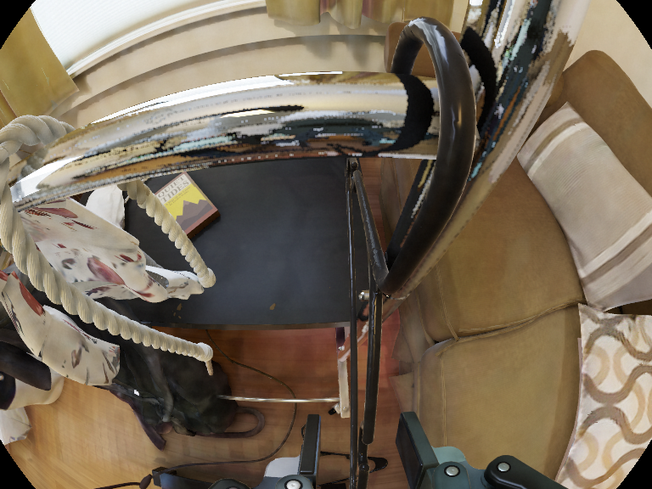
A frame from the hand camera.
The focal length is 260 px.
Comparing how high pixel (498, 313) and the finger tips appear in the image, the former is higher.
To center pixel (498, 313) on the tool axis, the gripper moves 31 centimetres to the right and 6 centimetres down.
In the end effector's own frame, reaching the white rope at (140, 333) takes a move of 13 centimetres to the left, 3 centimetres up and 2 centimetres forward.
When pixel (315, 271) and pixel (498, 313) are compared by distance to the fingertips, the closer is pixel (315, 271).
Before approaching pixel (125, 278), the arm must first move 23 centimetres to the left and 4 centimetres up.
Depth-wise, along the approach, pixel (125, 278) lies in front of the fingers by 12 centimetres.
